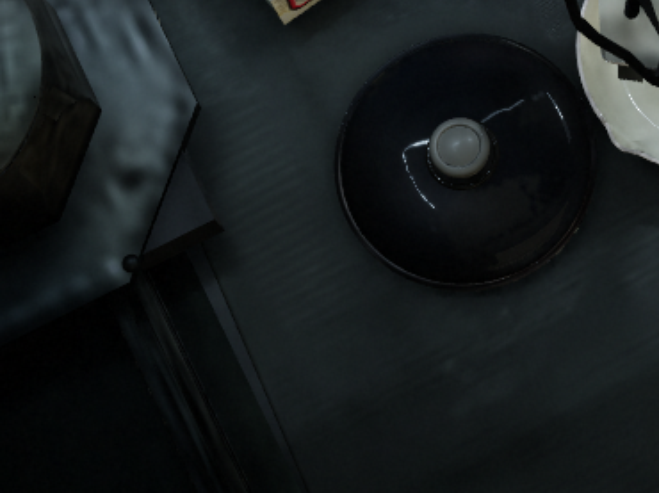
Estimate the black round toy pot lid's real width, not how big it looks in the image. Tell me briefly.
118 mm
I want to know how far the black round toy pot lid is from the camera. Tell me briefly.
1151 mm.
